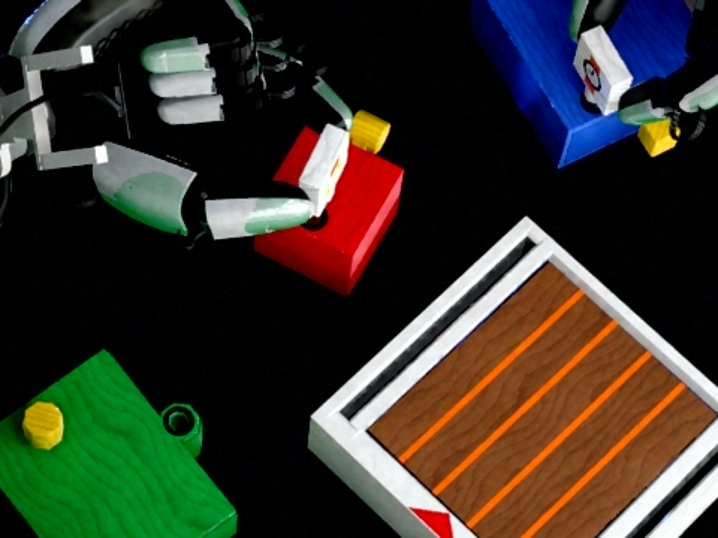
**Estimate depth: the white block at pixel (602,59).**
~1.31 metres.

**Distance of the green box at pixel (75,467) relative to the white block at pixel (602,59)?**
~0.33 metres.

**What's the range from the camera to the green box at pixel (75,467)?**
~1.28 metres.

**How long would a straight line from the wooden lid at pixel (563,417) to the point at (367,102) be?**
~0.22 metres.

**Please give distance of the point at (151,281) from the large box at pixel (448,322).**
~0.16 metres.

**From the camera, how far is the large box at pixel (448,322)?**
~1.33 metres.

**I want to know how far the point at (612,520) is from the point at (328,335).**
~0.18 metres.

